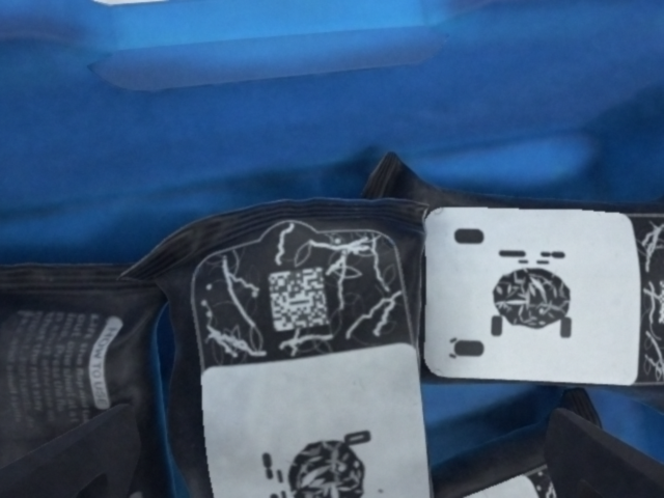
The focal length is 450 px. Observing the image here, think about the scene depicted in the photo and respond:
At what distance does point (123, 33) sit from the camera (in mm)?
92

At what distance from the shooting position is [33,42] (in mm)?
81

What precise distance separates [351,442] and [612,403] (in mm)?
139

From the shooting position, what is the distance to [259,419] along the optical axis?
0.359 feet

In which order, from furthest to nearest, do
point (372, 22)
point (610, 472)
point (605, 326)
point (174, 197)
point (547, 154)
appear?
point (547, 154), point (174, 197), point (605, 326), point (372, 22), point (610, 472)

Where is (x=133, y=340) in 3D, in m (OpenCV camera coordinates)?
(-0.055, 0.025, 0.125)

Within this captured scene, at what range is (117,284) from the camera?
13.2 cm

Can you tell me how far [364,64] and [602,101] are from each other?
105 mm

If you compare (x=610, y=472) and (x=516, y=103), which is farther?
(x=516, y=103)

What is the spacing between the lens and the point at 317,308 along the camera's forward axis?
0.355 feet

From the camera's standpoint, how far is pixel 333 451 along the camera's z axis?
0.11m

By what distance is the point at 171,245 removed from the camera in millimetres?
121

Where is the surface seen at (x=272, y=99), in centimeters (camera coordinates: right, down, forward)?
(-1.5, -3.9, 11.7)

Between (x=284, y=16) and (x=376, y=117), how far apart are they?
0.05m

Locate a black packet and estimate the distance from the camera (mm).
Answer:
[276,409], 108 mm

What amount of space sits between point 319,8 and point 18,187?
0.331 ft

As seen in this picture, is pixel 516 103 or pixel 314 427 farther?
pixel 516 103

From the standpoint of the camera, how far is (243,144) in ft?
0.44
